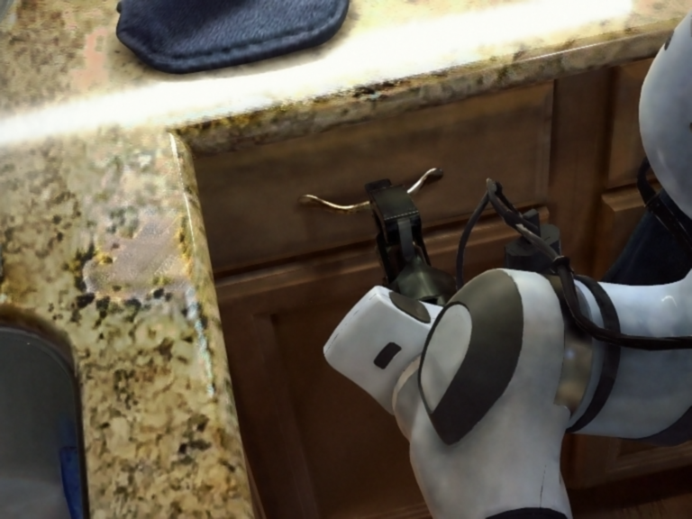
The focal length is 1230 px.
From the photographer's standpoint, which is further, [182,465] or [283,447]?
[283,447]

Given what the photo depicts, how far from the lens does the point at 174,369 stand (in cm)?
79.4

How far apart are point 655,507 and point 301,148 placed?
93.6 centimetres

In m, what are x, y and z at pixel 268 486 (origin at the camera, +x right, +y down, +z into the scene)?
(-0.088, 0.255, 1.384)

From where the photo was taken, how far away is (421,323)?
81.7 centimetres

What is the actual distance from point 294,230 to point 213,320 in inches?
10.09

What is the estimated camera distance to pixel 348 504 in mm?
1478

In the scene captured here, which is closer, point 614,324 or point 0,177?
point 614,324

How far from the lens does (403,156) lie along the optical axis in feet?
3.353

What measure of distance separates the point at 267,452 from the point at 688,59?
2.862ft

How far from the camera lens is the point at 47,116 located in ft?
3.125

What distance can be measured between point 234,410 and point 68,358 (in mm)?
120

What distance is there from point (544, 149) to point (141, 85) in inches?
13.63

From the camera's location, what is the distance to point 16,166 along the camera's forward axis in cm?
92.2

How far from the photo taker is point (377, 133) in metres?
0.996

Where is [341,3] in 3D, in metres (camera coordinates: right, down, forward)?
(-0.003, -0.206, 0.986)

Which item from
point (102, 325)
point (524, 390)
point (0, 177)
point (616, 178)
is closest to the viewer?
point (524, 390)

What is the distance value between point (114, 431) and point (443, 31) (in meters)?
0.415

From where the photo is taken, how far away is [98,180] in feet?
2.969

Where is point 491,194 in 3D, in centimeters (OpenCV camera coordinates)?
(9.8, -4.4, 82.7)

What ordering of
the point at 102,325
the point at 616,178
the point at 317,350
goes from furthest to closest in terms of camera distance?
the point at 317,350 > the point at 616,178 > the point at 102,325

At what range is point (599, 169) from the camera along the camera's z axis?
1.116 m

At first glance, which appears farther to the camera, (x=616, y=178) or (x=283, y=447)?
(x=283, y=447)
